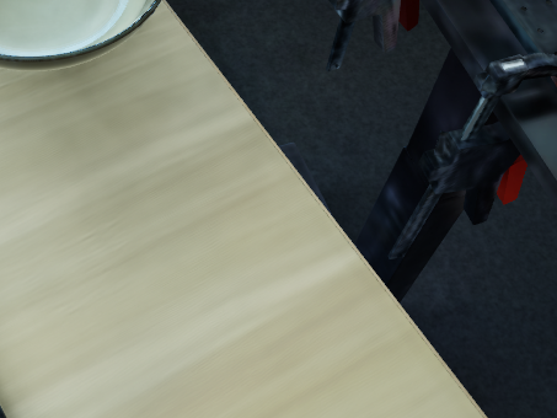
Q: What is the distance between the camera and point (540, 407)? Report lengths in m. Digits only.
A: 1.44
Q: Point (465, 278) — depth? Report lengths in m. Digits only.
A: 1.53
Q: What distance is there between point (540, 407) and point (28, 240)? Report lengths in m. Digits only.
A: 1.03
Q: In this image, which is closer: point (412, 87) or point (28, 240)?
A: point (28, 240)
